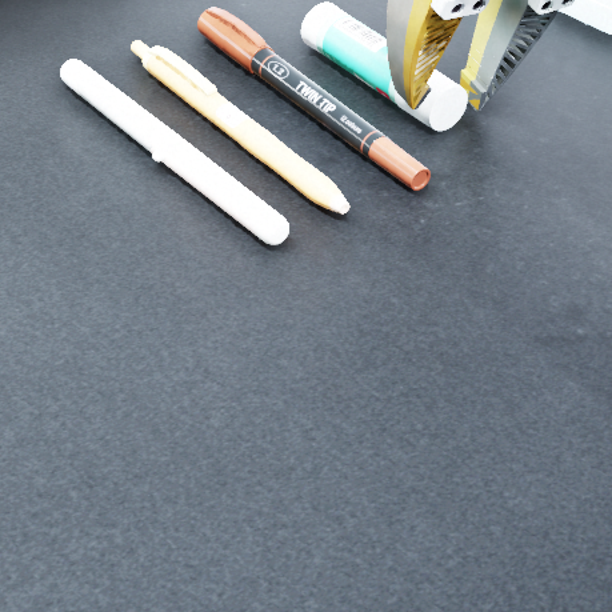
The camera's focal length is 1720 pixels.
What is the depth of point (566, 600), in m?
0.47
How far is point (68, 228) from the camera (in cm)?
61.3
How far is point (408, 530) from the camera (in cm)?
49.5
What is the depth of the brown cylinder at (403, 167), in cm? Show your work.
Real size: about 2.6 cm
Endpoints: (373, 144), (426, 185)
Size in pixels = sqrt((426 - 373)^2 + (185 - 144)^2) = 67 px
Depth = focal length * real size / size in pixels = 1720 * 2.6 / 67 = 66.7 cm
